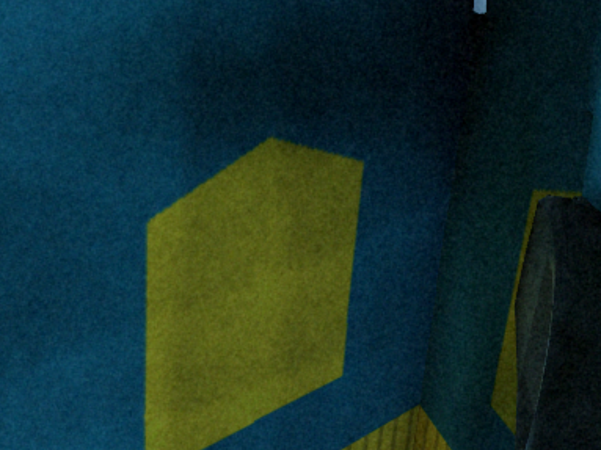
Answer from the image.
Q: Is point (151, 290) less than 0.09 metres out from the lens?
A: nope
Q: Where along the depth axis is point (369, 383), counting from the camera?
A: 0.275 metres.
Q: How far is it from point (593, 254) over to point (40, 364)?
A: Estimated: 0.127 metres.
Q: Need the closer of point (40, 364) and point (593, 254) to the camera.
A: Point (593, 254) is the nearer one.
Q: From where this photo was taken, how far away is point (427, 417)?
A: Approximately 0.295 metres.
Q: Which lies at the greater depth: point (57, 188) or point (575, 215)?
A: Point (57, 188) sits farther back.
Q: What is the Euclidean distance between point (427, 417) and point (369, 383)?
A: Around 0.032 metres, point to point.
